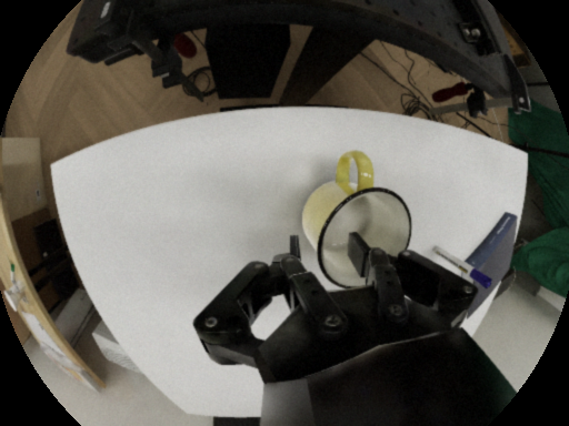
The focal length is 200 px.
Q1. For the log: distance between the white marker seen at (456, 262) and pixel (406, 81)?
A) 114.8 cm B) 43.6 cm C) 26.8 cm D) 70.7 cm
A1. A

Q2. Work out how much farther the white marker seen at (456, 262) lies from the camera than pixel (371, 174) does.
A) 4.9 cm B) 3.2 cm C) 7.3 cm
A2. C

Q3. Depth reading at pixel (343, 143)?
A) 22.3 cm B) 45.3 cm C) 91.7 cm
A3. A

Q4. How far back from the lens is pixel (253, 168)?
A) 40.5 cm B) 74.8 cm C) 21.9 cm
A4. C

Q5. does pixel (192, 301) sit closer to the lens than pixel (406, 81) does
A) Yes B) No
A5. A

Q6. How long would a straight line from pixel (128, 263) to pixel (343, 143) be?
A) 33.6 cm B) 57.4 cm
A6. A

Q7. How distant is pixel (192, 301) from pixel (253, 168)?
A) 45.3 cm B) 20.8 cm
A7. B

